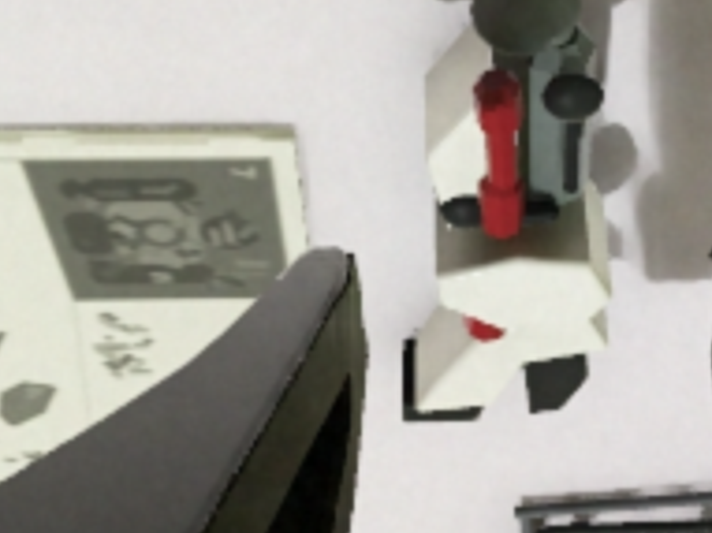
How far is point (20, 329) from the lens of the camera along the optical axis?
0.22m

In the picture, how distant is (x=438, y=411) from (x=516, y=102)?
0.255 feet

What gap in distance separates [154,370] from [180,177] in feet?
0.17

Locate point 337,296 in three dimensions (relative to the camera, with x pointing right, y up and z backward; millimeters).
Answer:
(-1, -3, -121)

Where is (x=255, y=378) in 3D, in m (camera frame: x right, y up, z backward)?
(-0.007, -0.008, -0.101)

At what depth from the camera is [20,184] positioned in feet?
0.62

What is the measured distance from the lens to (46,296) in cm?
21.1

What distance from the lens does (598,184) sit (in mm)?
189

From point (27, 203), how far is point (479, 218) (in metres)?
0.06

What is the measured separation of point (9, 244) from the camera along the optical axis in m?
0.20

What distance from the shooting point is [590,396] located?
238mm

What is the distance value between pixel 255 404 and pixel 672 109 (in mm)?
97

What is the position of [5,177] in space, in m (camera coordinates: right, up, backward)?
(-0.046, 0.012, -0.188)

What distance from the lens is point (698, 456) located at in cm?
25.6

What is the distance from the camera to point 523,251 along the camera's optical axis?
0.17 metres

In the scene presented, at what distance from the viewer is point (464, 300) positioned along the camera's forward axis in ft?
0.58
